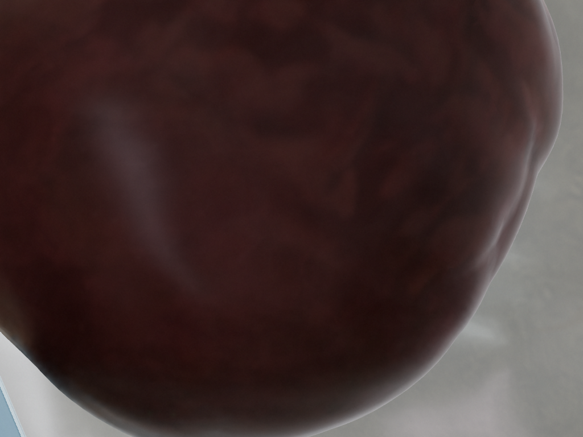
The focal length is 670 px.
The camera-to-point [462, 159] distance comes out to 6.3 centimetres.
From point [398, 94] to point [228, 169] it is 1.7 centimetres.
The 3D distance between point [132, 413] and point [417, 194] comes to 3.7 centimetres.
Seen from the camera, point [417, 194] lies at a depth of 6.1 centimetres.
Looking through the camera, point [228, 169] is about 5.5 centimetres away.
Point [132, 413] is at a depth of 6.9 centimetres.
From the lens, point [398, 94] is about 5.9 centimetres away.
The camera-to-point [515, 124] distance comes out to 6.9 centimetres.
